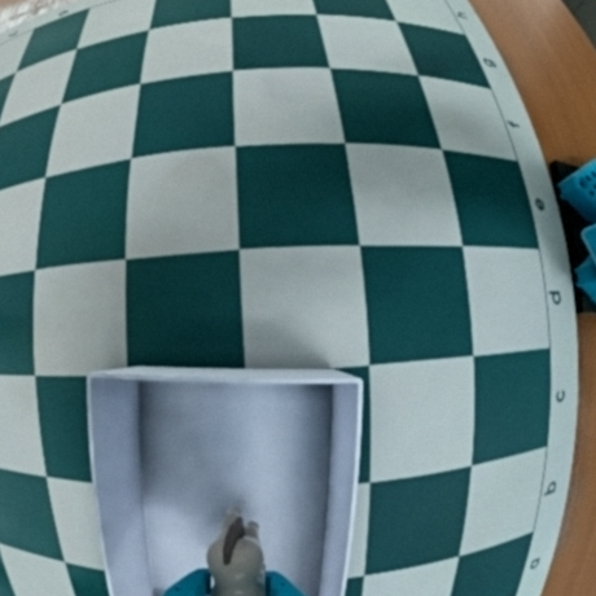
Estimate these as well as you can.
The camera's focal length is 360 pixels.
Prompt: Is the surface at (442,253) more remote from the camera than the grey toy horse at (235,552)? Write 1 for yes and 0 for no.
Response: 1

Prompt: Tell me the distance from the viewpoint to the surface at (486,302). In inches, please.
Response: It's about 6.7 inches away.

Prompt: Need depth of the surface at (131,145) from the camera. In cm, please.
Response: I'd say 16.8 centimetres.

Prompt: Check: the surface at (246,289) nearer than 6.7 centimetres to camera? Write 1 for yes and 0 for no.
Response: 0

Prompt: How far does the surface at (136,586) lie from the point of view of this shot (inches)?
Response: 4.5 inches.

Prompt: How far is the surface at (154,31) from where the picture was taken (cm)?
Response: Approximately 18.2 centimetres.

